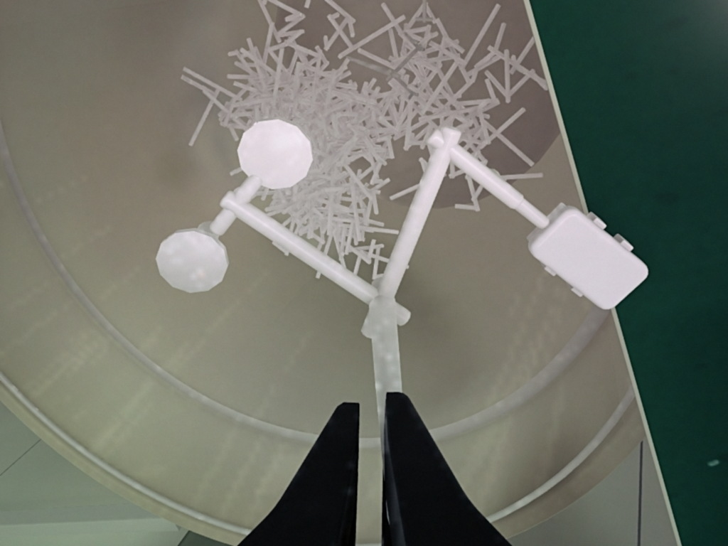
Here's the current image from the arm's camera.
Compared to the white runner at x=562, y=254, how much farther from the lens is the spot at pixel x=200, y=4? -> about 0.711 m
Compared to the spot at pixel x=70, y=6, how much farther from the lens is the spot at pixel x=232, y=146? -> about 0.277 m
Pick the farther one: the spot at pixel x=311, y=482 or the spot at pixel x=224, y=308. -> the spot at pixel x=224, y=308
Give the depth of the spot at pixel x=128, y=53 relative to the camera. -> about 0.781 m
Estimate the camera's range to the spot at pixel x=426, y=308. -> about 0.850 m
